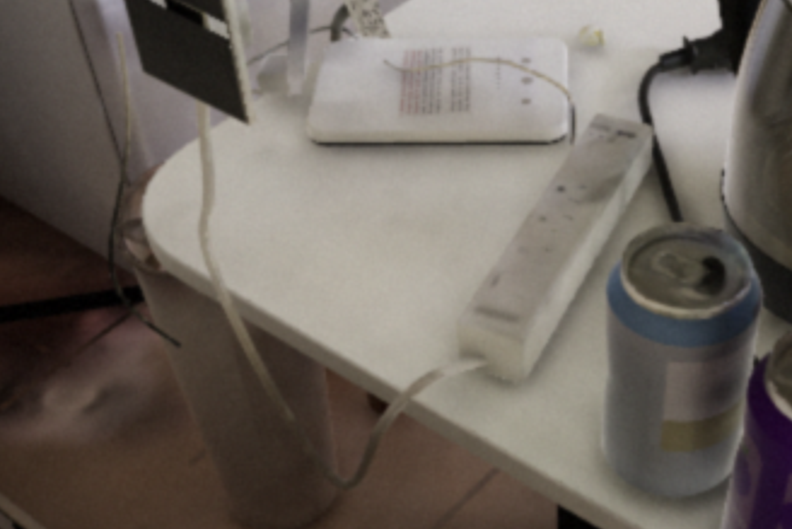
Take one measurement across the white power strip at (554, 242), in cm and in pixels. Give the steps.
Real size ≈ 4.5 cm
Edges: (521, 223), (591, 264)
Size in the image = √((591 - 521)² + (264 - 223)²) = 81 px
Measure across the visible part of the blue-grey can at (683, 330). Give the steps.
Real size ≈ 12.8 cm
Edges: (677, 497), (687, 222)
Size in the image = √((687 - 677)² + (497 - 222)²) = 275 px
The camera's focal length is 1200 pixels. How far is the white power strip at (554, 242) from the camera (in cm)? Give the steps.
Distance = focal length × real size / size in the image = 1200 × 4.5 / 81 = 66.7 cm
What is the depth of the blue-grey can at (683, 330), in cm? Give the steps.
Distance = focal length × real size / size in the image = 1200 × 12.8 / 275 = 55.9 cm
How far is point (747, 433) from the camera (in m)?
0.467
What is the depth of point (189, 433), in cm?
159.4
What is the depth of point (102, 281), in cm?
181.0
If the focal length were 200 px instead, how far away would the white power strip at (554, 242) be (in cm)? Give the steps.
Distance = focal length × real size / size in the image = 200 × 4.5 / 81 = 11.1 cm
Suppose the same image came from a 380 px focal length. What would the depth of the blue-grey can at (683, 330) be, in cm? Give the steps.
Distance = focal length × real size / size in the image = 380 × 12.8 / 275 = 17.7 cm
